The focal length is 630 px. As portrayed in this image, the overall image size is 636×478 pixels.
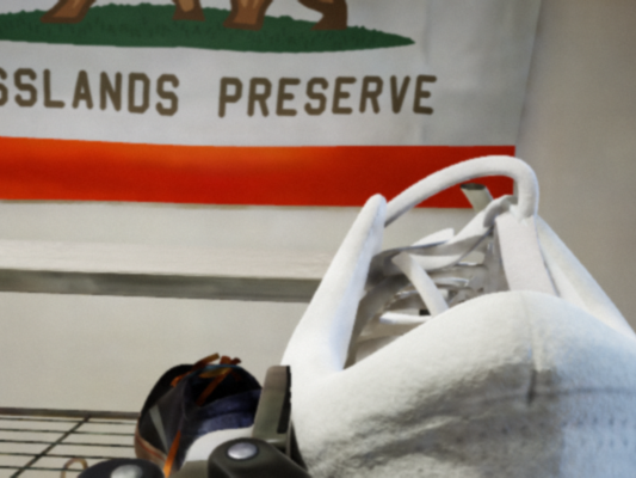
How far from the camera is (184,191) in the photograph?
126.3 cm

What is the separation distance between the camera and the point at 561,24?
1.227 meters

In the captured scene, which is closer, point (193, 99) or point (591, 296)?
point (591, 296)

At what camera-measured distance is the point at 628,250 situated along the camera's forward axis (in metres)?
1.252

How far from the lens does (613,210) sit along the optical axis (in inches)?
49.12

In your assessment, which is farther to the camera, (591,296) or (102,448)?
(102,448)

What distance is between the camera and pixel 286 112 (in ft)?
4.080

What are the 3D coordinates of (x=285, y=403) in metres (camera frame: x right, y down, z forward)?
(-0.007, 0.034, 0.131)

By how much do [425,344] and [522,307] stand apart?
0.016 metres

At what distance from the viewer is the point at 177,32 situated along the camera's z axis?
1.244 m

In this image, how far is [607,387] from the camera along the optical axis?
0.098 metres

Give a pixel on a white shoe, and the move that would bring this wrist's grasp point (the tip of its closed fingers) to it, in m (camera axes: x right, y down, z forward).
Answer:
(504, 359), offset (-0.008, -0.019, -0.070)

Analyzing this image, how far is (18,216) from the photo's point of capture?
4.222 feet

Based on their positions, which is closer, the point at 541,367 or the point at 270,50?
the point at 541,367

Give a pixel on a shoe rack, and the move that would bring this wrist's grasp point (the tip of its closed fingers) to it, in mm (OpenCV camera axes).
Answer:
(81, 273), offset (-208, -12, 301)

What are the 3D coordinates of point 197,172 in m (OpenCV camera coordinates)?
(-0.238, -0.131, 1.259)

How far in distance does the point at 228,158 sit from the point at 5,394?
0.666 m

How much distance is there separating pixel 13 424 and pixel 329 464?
1397mm

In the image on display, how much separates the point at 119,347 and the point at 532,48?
3.346ft
